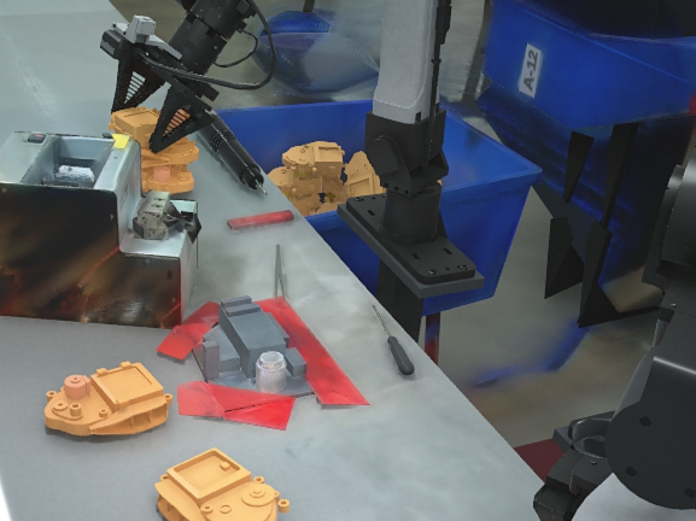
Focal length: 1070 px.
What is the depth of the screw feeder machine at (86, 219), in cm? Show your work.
Real size ≈ 18.7 cm
Edges: (78, 322), (93, 136)
Size in the image = √((93 − 78)² + (322 − 136)²) = 187 px
Depth = focal length × real size ÷ size in the image = 1070 × 18.7 ÷ 187 = 107.0 cm
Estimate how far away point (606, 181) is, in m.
2.365
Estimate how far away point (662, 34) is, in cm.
210.9
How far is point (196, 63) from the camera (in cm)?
124.9
